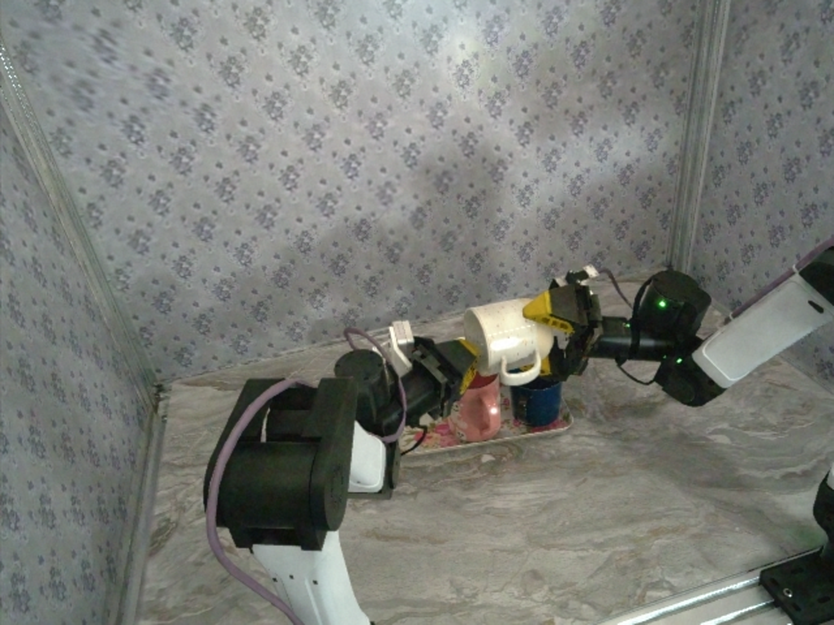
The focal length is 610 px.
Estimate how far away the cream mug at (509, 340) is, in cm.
78.9
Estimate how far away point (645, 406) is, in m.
1.023
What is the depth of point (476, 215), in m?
1.252
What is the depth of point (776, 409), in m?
0.987
